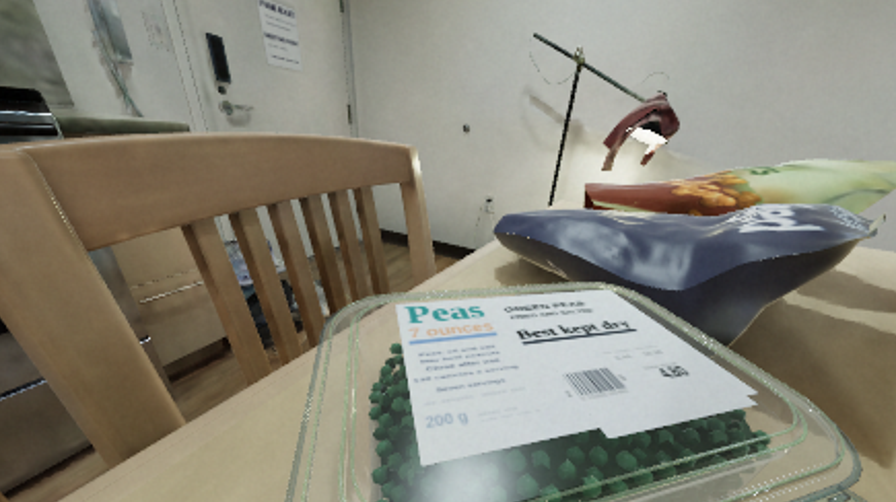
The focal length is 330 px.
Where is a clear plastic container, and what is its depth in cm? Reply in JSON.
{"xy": [427, 424], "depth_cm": 9.8}
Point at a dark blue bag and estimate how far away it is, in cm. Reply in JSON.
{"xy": [740, 249], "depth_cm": 20.3}
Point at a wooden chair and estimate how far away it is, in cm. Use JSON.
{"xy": [7, 235], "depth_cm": 15.4}
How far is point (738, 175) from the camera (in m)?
0.429
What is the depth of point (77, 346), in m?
0.175
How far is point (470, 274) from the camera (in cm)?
32.9
